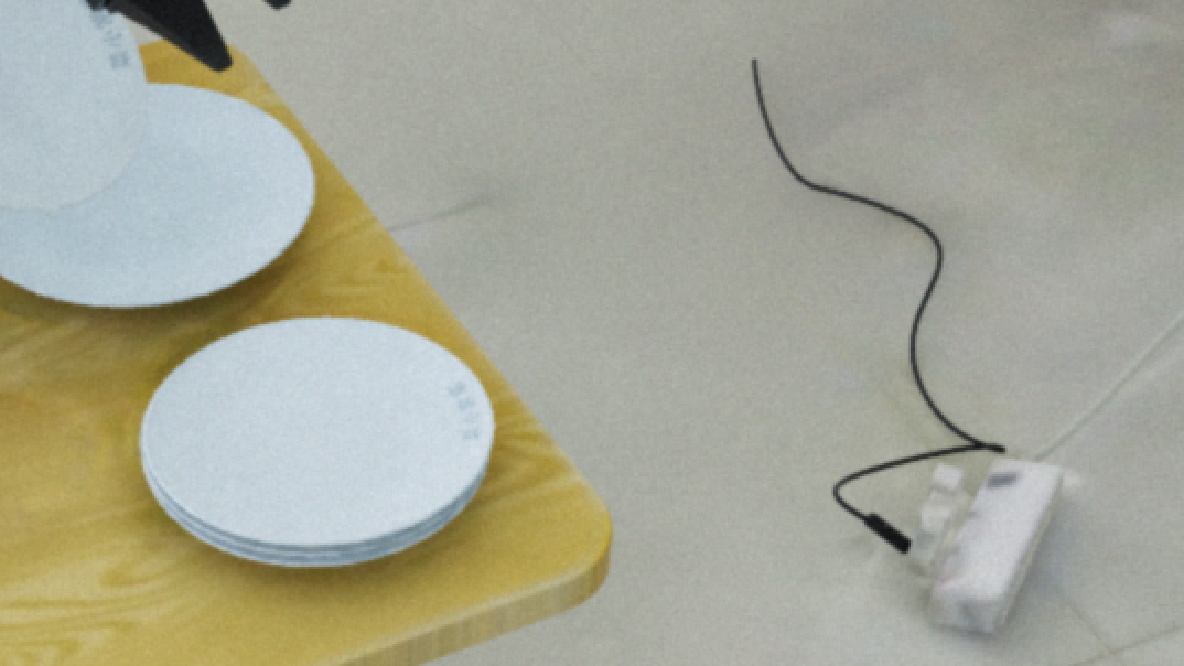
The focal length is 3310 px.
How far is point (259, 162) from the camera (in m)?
2.179
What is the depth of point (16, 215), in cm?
214.5
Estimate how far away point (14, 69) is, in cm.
203.2
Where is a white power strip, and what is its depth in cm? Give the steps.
Pixel: (999, 528)
Endpoints: (961, 528), (1031, 559)
Size in pixels = √((1031 − 961)² + (559 − 528)²) = 77 px
Actual size ≈ 6.5 cm
Depth = focal length × actual size ÷ size in pixels = 3310 × 6.5 ÷ 77 = 279.4 cm
